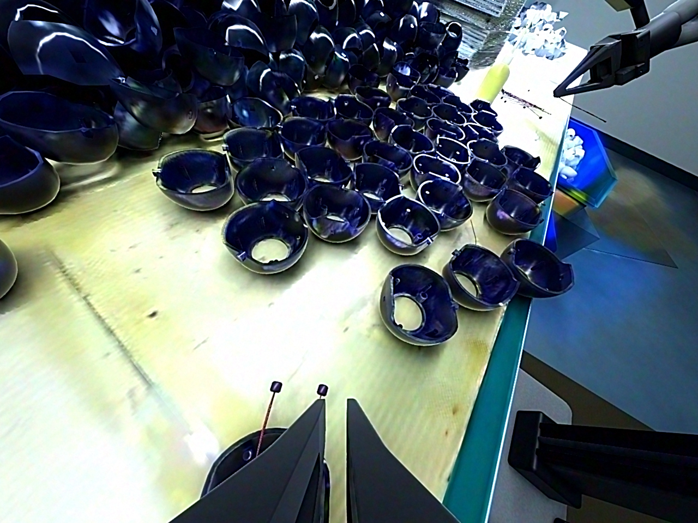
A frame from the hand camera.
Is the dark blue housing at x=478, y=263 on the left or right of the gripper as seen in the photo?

right

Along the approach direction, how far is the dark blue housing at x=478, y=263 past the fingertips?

approximately 158 mm

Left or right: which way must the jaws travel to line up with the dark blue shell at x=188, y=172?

left

